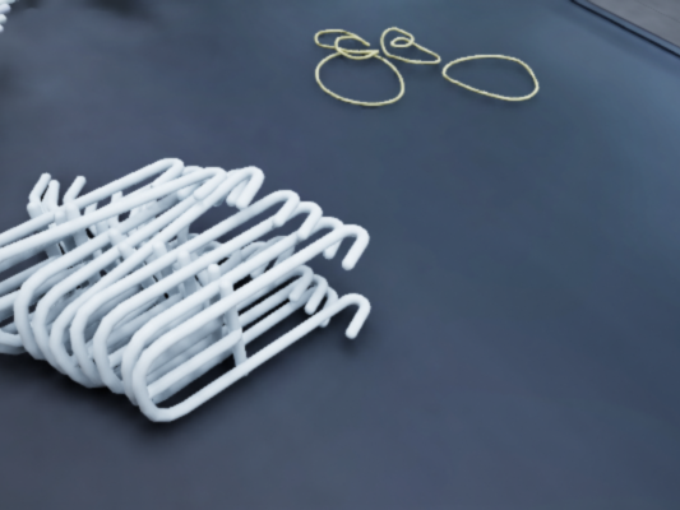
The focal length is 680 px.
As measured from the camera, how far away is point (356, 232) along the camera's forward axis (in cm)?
19.3

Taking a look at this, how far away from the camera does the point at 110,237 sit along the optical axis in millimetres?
185

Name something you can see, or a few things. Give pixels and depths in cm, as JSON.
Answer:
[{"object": "bent white rods", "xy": [161, 267], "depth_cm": 18.2}]

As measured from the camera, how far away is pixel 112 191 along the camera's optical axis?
200 millimetres

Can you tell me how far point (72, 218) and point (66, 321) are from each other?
28mm

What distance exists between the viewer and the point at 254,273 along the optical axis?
211mm

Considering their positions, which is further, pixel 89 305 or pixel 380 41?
pixel 380 41

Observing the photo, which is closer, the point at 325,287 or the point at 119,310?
the point at 119,310

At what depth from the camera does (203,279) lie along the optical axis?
201mm

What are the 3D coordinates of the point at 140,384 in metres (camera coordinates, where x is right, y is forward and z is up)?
(-0.048, 0.166, -0.031)

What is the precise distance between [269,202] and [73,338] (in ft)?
0.217

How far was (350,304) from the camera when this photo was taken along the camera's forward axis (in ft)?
0.698

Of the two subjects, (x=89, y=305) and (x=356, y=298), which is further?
(x=356, y=298)

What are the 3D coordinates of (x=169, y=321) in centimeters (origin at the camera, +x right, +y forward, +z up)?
(-4.2, 16.8, -1.6)

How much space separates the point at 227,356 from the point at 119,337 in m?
0.031

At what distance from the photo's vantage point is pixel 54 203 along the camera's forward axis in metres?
0.225

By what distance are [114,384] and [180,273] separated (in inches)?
1.30

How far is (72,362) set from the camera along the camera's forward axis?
7.10 inches
